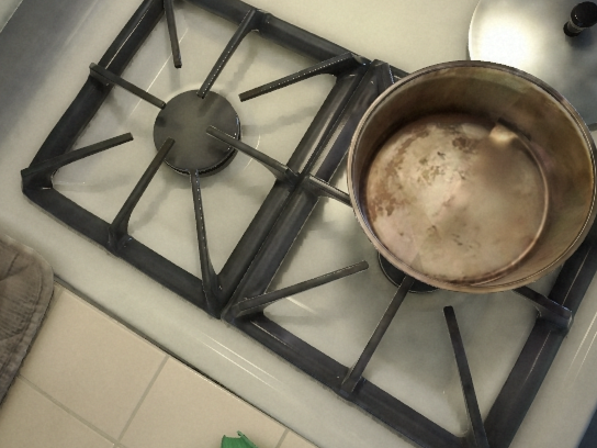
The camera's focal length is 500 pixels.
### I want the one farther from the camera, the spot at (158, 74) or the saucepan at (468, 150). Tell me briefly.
The spot at (158, 74) is the more distant one.

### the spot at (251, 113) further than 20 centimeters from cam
yep

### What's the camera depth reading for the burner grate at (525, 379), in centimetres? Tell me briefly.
Maybe 38.2 centimeters.

